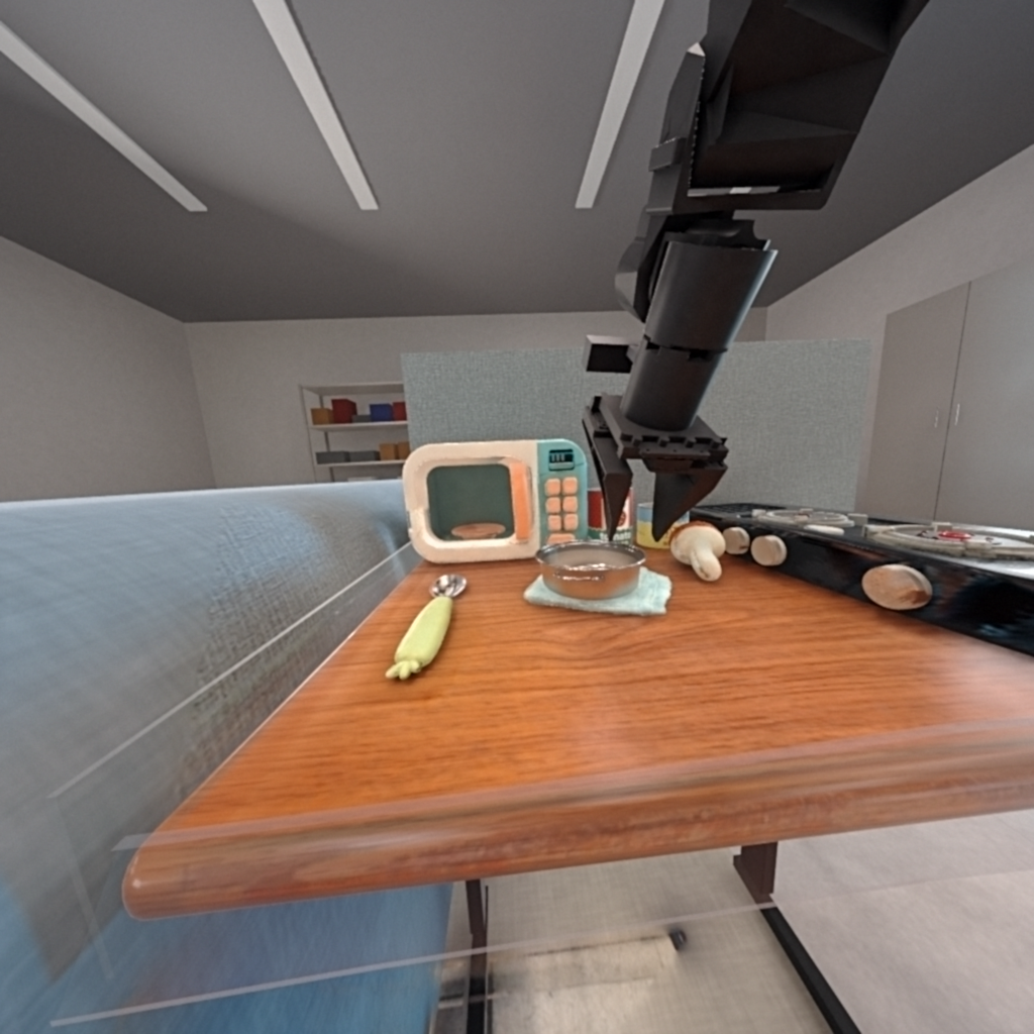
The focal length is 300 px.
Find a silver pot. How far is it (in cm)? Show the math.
Location: (606, 576)
Edge pixels: (541, 570), (639, 570)
Size in the image = 639 - 541 = 98 px
Real size ≈ 8.3 cm
Distance from the camera = focal length × real size / size in the image = 300 × 8.3 / 98 = 25.4 cm
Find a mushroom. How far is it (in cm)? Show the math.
Location: (694, 551)
Edge pixels: (676, 527), (717, 559)
Size in the image = √((717 - 676)² + (559 - 527)²) = 52 px
Real size ≈ 5.9 cm
Distance from the camera = focal length × real size / size in the image = 300 × 5.9 / 52 = 34.0 cm
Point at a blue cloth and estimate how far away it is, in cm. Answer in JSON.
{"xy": [648, 598], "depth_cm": 25.3}
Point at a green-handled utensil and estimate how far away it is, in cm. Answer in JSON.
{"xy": [423, 631], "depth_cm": 19.8}
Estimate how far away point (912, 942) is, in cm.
49.5
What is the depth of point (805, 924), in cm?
52.1
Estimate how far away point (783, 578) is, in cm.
29.1
